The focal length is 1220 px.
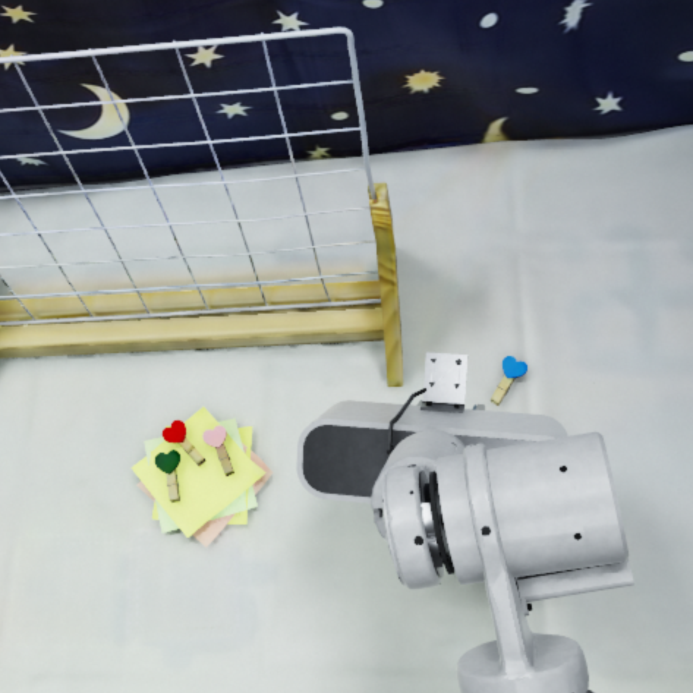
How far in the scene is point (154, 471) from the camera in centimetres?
97.3

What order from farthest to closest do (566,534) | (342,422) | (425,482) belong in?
(342,422), (425,482), (566,534)

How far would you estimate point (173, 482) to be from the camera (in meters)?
0.957

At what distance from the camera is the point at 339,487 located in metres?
0.745

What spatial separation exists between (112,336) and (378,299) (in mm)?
223

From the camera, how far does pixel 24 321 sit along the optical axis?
1.019 metres

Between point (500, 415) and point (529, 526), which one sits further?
point (500, 415)

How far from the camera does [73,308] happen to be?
40.26 inches

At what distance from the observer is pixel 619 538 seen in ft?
1.842

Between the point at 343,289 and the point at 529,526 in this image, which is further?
the point at 343,289

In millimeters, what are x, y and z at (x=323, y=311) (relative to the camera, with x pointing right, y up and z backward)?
(-19, 29, -1000)

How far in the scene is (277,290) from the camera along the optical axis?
1.011 m

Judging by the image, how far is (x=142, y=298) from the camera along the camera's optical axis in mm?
1020

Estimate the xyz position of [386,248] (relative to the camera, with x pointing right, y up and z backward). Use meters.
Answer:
(0.028, 0.070, -0.869)

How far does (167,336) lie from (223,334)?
0.153ft

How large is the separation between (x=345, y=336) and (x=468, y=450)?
41.8 centimetres

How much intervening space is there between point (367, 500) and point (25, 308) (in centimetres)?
39.6
